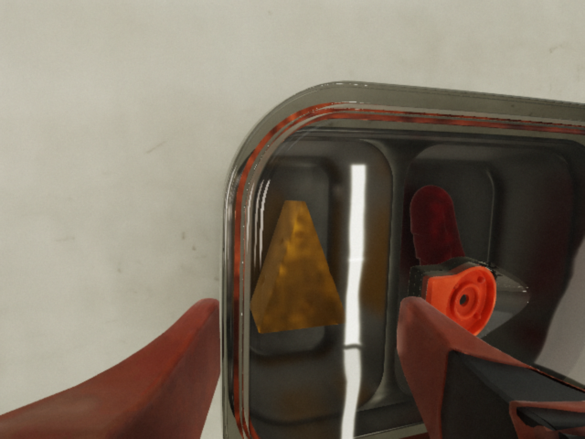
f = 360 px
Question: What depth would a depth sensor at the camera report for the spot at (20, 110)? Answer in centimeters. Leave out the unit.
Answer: 16.9

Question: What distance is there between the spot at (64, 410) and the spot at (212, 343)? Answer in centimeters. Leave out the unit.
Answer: 5.1

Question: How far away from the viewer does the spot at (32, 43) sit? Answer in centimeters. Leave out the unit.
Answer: 16.7

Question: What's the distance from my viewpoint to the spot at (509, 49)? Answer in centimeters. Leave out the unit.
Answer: 24.8

